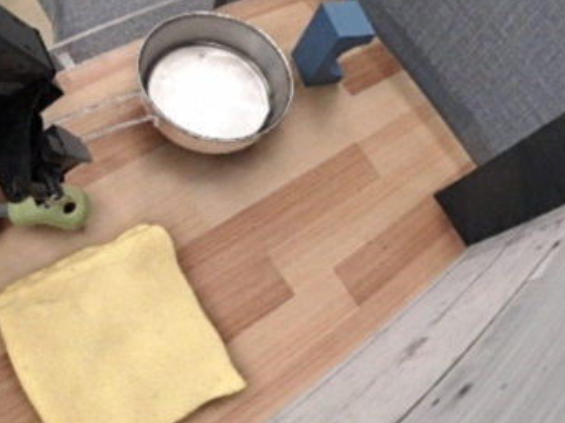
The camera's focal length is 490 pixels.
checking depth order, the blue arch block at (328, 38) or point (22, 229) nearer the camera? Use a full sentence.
Of the blue arch block at (328, 38) and point (22, 229), the one in front from the camera's view is point (22, 229).
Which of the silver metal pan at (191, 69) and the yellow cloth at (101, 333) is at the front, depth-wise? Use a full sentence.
In the comparison between the silver metal pan at (191, 69) and the yellow cloth at (101, 333), the closer to the camera is the yellow cloth.
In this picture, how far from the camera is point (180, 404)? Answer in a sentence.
The distance between the camera and point (180, 404) comes out to 23.9cm.
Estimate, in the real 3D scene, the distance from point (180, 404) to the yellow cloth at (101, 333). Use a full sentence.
A straight line from point (180, 404) to the yellow cloth at (101, 333) would be 5.6cm long.
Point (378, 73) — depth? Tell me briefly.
The z-distance from the camera to point (378, 73) is 37.4cm.
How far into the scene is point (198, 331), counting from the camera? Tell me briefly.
The camera sees point (198, 331) at a depth of 25.4cm.
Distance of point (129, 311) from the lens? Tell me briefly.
The range from the camera to point (129, 311) is 24.5cm.
